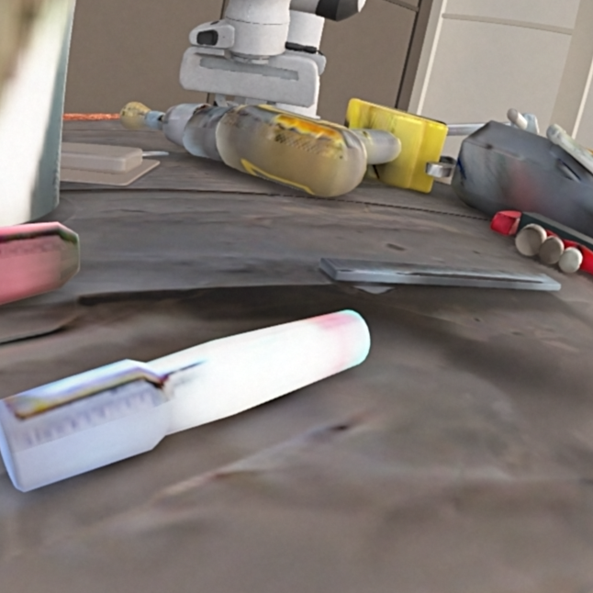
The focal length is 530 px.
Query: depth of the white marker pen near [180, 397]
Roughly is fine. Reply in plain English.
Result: It's 11 centimeters away.
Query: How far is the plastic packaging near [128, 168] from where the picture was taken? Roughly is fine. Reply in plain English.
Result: Estimated at 37 centimeters.
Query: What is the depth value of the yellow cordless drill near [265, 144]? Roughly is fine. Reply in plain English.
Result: Roughly 39 centimeters.
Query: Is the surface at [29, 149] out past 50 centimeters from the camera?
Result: No
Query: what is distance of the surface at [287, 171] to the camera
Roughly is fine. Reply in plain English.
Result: 39 centimeters.
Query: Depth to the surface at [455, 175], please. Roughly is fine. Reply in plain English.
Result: It's roughly 50 centimeters from the lens.
